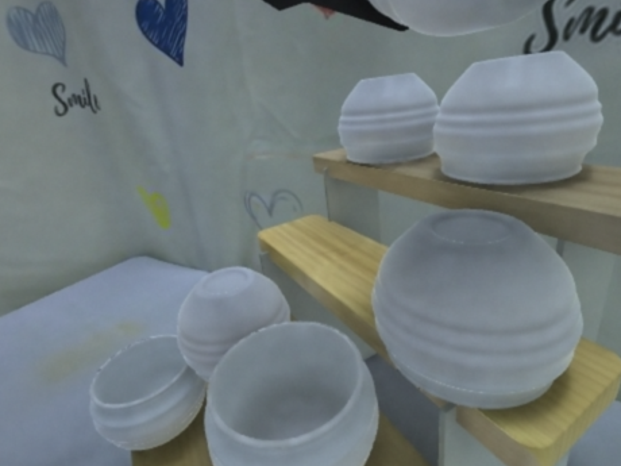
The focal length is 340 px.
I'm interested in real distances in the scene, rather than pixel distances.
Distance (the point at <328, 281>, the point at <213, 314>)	0.057 m
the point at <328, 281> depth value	0.169 m
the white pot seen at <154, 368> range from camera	0.224 m
